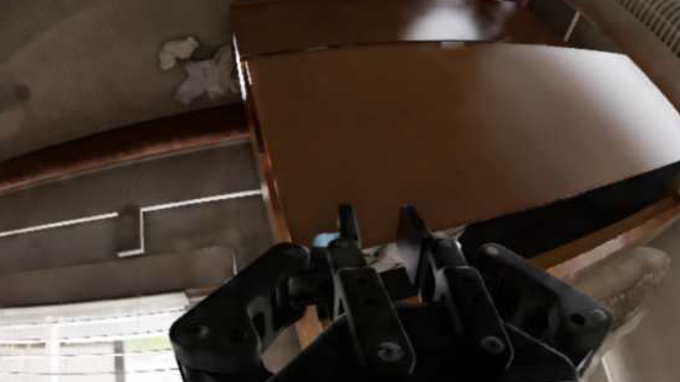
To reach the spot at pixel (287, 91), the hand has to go left.
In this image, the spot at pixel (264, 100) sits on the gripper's left.
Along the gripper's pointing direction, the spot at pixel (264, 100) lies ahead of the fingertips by 14.3 cm.
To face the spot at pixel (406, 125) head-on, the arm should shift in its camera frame up.
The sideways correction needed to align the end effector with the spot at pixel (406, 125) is 4.3 cm to the right.
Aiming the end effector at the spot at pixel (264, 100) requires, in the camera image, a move up.
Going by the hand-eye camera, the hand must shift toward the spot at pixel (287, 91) up.
